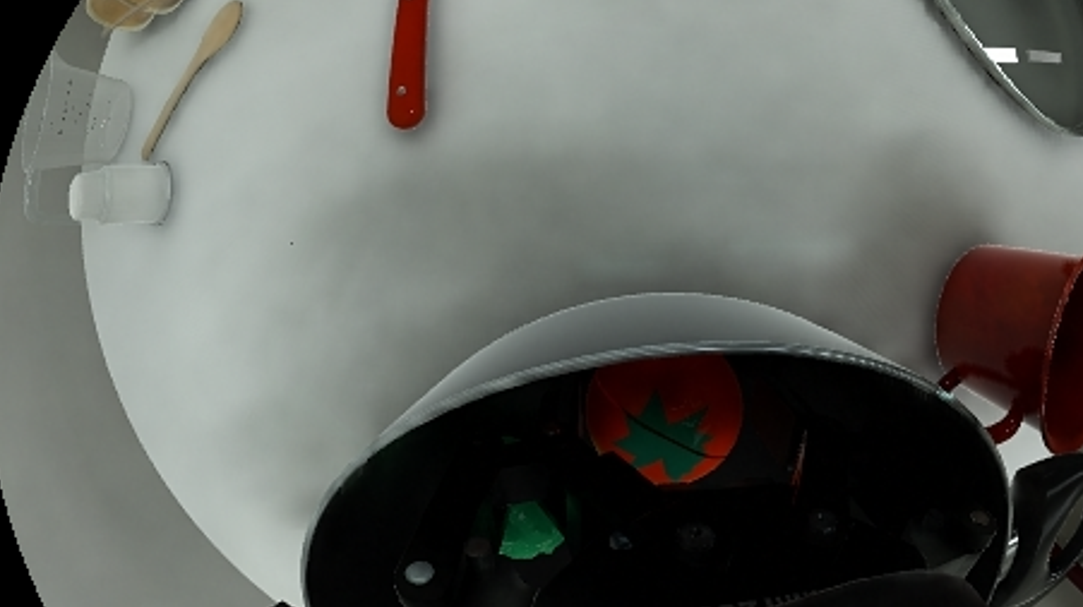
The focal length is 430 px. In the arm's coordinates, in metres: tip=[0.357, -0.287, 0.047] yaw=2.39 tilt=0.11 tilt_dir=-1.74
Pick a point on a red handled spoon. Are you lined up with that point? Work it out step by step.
Red handled spoon: pixel (409, 44)
Going straight down, the gripper lands at: (663, 383)
Gap right in the image: about -0.112 m
Gap up in the image: about 0.147 m
Image right, in the arm's axes = (cos(yaw), sin(yaw)) = (cos(2.39), sin(2.39)) = (-0.731, 0.683)
Image up, in the arm's axes = (-sin(yaw), cos(yaw)) = (-0.683, -0.731)
Move = gap right * image right + gap up * image up = -0.112 * (-0.731, 0.683) + 0.147 * (-0.683, -0.731) = (-0.019, -0.184) m
Goal = tip + move = (0.357, -0.287) + (-0.019, -0.184) = (0.338, -0.471) m
Length of the move = sqrt((-0.019)^2 + (-0.184)^2) = 0.185 m
Lined up (within 0.02 m)? 0.185 >= 0.02, so no
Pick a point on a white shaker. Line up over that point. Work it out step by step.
White shaker: pixel (150, 183)
Going straight down, the gripper lands at: (663, 383)
Gap right in the image: about -0.307 m
Gap up in the image: about 0.113 m
Image right, in the arm's axes = (cos(yaw), sin(yaw)) = (cos(2.39), sin(2.39)) = (-0.731, 0.683)
Image up, in the arm's axes = (-sin(yaw), cos(yaw)) = (-0.683, -0.731)
Move = gap right * image right + gap up * image up = -0.307 * (-0.731, 0.683) + 0.113 * (-0.683, -0.731) = (0.147, -0.292) m
Goal = tip + move = (0.357, -0.287) + (0.147, -0.292) = (0.504, -0.579) m
Length of the move = sqrt(0.147^2 + (-0.292)^2) = 0.327 m
Lined up to begin with (within 0.02 m)? 0.327 >= 0.02, so no
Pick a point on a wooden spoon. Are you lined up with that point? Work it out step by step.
Wooden spoon: pixel (224, 34)
Going straight down, the gripper lands at: (663, 383)
Gap right in the image: about -0.259 m
Gap up in the image: about 0.201 m
Image right, in the arm's axes = (cos(yaw), sin(yaw)) = (cos(2.39), sin(2.39)) = (-0.731, 0.683)
Image up, in the arm's axes = (-sin(yaw), cos(yaw)) = (-0.683, -0.731)
Move = gap right * image right + gap up * image up = -0.259 * (-0.731, 0.683) + 0.201 * (-0.683, -0.731) = (0.052, -0.324) m
Goal = tip + move = (0.357, -0.287) + (0.052, -0.324) = (0.409, -0.611) m
Length of the move = sqrt(0.052^2 + (-0.324)^2) = 0.328 m
Lined up (within 0.02 m)? 0.328 >= 0.02, so no
